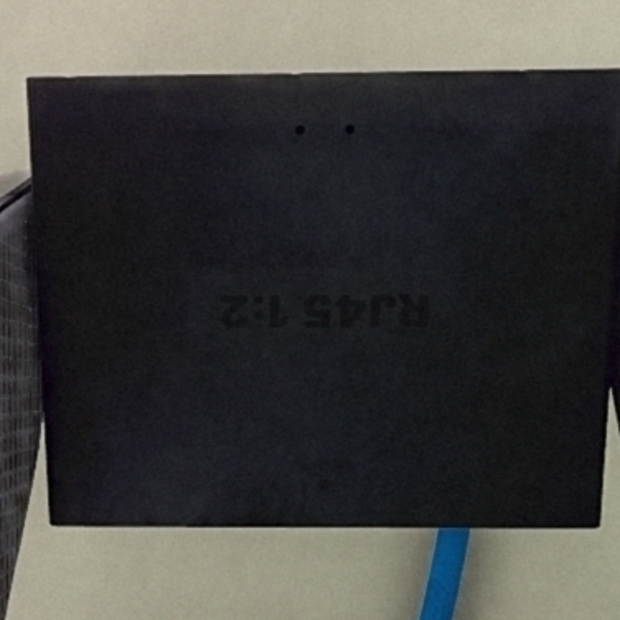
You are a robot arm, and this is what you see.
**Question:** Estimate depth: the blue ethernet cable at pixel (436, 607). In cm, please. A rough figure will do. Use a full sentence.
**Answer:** From the viewpoint of this photo, the blue ethernet cable at pixel (436, 607) is 15 cm away.

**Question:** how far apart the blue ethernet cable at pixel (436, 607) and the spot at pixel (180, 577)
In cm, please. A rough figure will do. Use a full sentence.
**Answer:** A straight line from the blue ethernet cable at pixel (436, 607) to the spot at pixel (180, 577) would be 5 cm long.

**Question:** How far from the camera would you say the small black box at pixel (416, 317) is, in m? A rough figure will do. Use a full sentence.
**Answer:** Seen from the camera, the small black box at pixel (416, 317) lies at a depth of 0.09 m.

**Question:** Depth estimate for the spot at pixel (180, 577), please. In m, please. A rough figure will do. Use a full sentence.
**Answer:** In this image, the depth of the spot at pixel (180, 577) is roughly 0.17 m.

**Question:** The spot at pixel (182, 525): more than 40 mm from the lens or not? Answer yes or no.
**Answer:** yes

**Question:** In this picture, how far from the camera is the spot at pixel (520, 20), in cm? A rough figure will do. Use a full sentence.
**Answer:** Along the camera's viewing axis, the spot at pixel (520, 20) is 17 cm out.

